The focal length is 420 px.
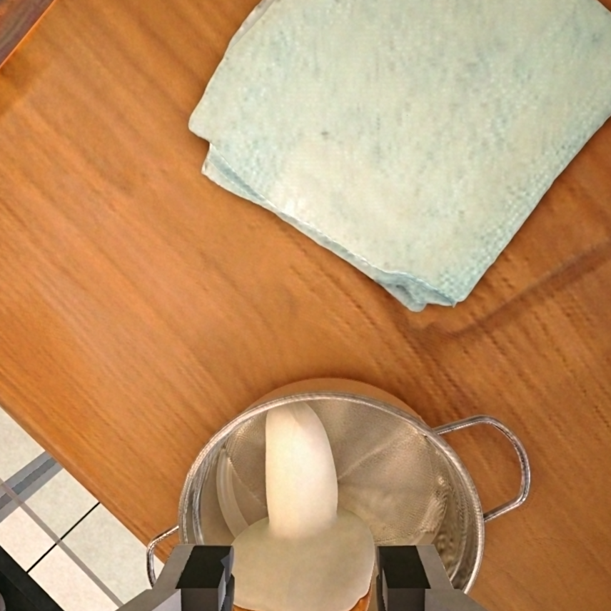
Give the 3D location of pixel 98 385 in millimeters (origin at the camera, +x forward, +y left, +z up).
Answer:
(170, 82, -32)

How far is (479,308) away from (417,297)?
0.94 inches

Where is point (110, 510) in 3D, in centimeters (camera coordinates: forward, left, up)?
(18.1, 8.2, -8.6)

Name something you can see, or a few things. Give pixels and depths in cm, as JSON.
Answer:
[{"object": "light blue folded cloth", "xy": [353, 68], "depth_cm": 13.2}]

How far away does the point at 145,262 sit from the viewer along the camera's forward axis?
0.159 m

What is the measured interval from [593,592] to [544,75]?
196 mm

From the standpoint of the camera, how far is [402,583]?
0.094 metres

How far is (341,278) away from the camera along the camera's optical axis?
6.02 inches

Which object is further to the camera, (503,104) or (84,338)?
(84,338)

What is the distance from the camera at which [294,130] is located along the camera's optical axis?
13.7 cm

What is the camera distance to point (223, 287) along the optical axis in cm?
15.8

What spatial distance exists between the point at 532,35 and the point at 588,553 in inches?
7.48

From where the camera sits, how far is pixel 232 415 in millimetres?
167

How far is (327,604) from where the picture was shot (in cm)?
12.7

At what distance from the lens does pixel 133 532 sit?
182mm

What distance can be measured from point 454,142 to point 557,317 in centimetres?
7.3

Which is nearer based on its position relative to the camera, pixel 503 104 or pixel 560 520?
pixel 503 104
